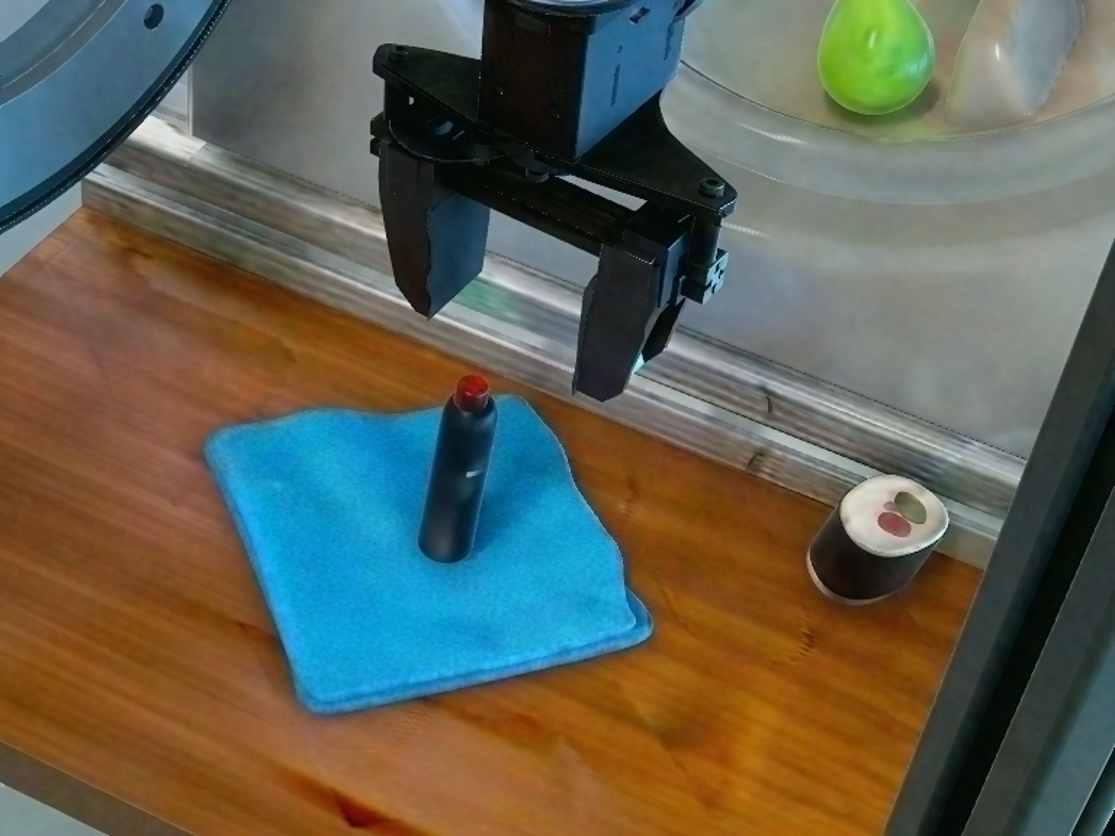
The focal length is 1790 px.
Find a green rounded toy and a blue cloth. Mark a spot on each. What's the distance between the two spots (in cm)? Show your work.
Green rounded toy: pixel (896, 60), depth ≈ 52.9 cm
Blue cloth: pixel (352, 627), depth ≈ 50.0 cm
Offset across the image ≈ 22.8 cm
Depth offset = 52.9 - 50.0 = 2.9 cm
Straight-line distance = sqrt(offset across the image^2 + depth offset^2) = sqrt(22.8^2 + 2.9^2) = 23.0 cm
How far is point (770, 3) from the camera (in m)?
0.594
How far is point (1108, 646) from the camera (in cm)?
15.6
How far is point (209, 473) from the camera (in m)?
0.544
